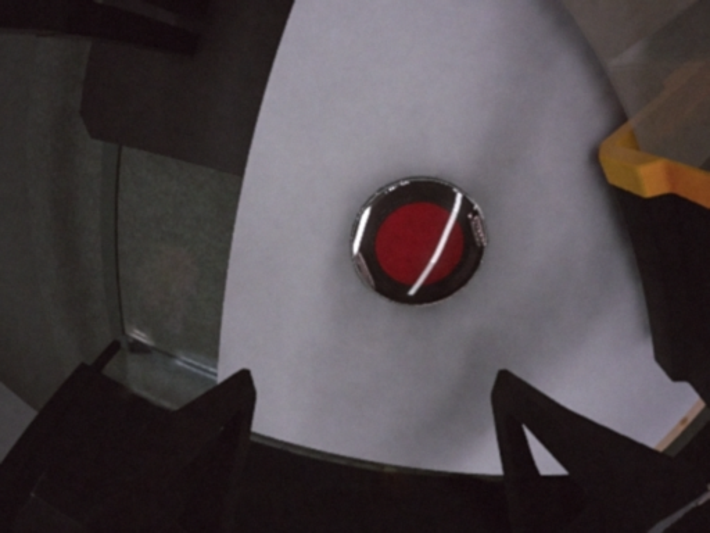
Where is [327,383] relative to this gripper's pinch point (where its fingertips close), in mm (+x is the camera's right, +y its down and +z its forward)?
(-23, 31, 87)

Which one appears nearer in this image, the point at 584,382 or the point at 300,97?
the point at 300,97

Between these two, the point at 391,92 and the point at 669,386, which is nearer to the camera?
the point at 391,92

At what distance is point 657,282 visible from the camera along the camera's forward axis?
0.11 m

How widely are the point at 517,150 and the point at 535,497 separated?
13.6cm

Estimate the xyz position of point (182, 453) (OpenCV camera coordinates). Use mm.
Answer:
(-40, 43, 60)

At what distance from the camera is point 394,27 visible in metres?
0.11

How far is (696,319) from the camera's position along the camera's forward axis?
96 mm

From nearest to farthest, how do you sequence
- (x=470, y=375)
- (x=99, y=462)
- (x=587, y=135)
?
(x=99, y=462) → (x=587, y=135) → (x=470, y=375)

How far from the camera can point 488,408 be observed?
200mm

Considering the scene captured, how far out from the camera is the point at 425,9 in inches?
4.15

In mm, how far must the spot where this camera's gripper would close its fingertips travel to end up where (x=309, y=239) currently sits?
76

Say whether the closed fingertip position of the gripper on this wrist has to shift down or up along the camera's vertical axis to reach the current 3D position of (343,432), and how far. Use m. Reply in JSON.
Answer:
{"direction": "down", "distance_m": 0.078}

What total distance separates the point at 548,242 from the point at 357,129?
0.11m

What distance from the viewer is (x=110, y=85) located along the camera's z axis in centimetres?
54.9

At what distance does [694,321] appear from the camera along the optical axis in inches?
3.90

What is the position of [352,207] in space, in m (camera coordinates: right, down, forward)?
(-0.001, -0.026, 0.145)

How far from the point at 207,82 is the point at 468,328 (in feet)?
2.21

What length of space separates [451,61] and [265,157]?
0.09 m

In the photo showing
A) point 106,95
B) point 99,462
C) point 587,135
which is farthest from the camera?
point 106,95

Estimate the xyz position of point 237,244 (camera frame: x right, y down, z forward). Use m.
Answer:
(-0.058, -0.011, 0.156)

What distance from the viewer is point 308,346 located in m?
0.18

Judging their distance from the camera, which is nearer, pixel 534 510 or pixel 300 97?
pixel 534 510

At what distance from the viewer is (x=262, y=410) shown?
0.21 meters

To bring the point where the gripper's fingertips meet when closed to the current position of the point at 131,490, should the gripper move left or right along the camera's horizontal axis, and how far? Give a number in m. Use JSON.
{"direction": "left", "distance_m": 0.048}

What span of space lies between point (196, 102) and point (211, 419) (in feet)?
2.29
